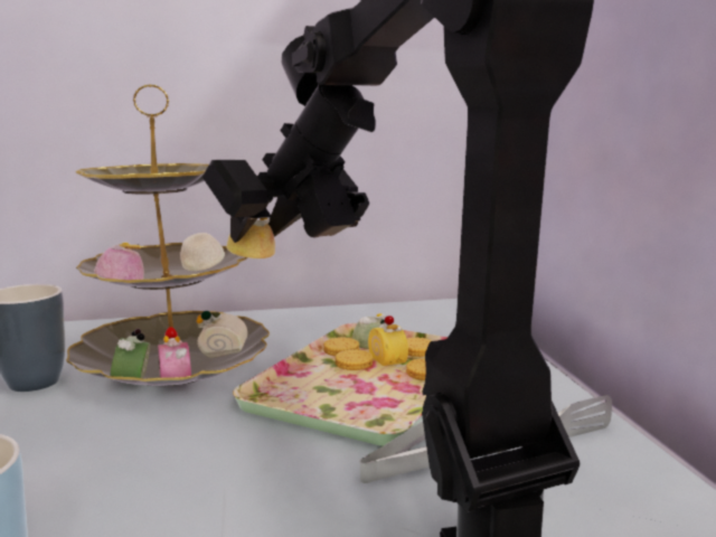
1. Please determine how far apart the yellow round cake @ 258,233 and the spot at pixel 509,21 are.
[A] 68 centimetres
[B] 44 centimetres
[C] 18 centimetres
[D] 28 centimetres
[B] 44 centimetres
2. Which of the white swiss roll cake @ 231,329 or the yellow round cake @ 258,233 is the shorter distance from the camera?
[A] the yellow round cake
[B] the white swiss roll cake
[A] the yellow round cake
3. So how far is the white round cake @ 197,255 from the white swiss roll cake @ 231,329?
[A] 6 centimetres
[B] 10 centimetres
[B] 10 centimetres
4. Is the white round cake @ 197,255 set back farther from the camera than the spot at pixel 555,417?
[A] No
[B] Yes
[B] Yes
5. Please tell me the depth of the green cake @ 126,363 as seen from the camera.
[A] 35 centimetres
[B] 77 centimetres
[B] 77 centimetres
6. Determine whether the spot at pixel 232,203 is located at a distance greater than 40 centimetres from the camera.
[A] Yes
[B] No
[A] Yes
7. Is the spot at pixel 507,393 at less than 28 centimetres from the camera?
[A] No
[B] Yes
[A] No
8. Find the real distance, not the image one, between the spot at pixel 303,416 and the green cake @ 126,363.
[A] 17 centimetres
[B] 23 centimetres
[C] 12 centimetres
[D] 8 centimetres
[B] 23 centimetres
